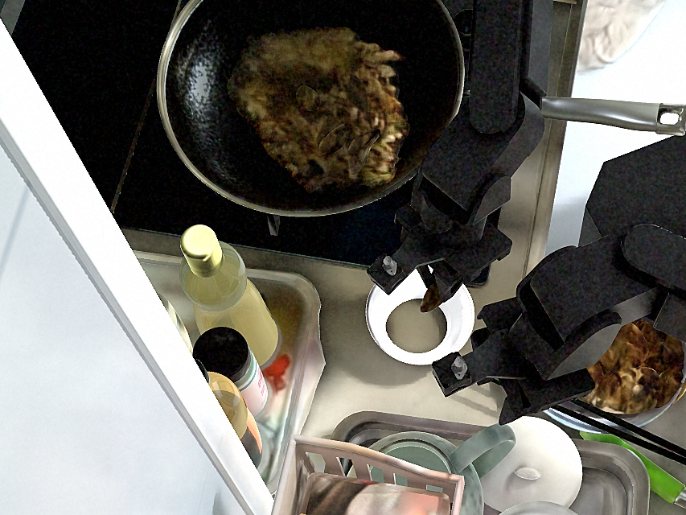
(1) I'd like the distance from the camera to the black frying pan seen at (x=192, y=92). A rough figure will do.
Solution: 1.4 metres.
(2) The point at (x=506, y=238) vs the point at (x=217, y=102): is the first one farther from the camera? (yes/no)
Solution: No.
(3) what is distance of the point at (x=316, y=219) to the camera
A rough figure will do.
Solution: 1.4 metres.
